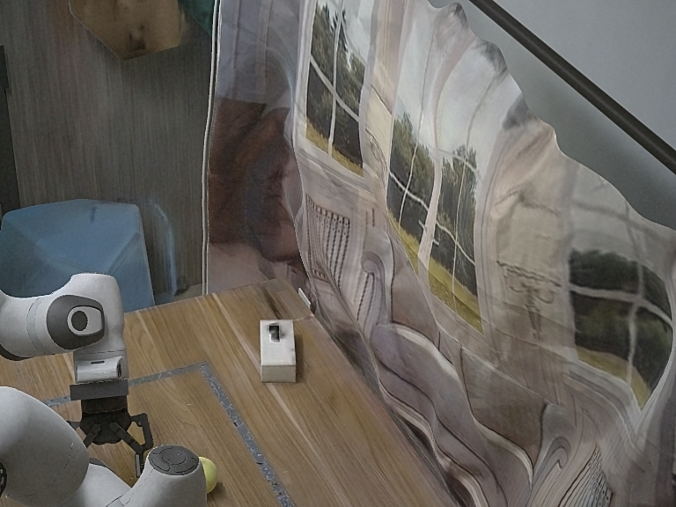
How far away from the viewer does the surface at (428, 120) sit?
6.3 ft.
what depth is the white socket box at (282, 344) at
8.1 ft.
Find the depth of the surface at (584, 149).
9.6 ft.
Please report the distance between the lens and the surface at (404, 8).
6.6 ft.
Which is further into the scene, the surface at (219, 157) or the surface at (117, 42)?
The surface at (117, 42).
Please tell me the depth of the surface at (584, 363) as seen from the camera.
5.6 ft.
Tell me how far it is between the white socket box at (282, 344) and the surface at (117, 42).
4.1 ft.
